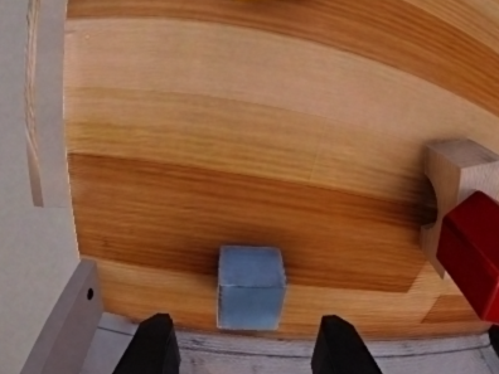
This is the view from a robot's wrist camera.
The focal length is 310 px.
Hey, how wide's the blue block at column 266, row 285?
~29 mm
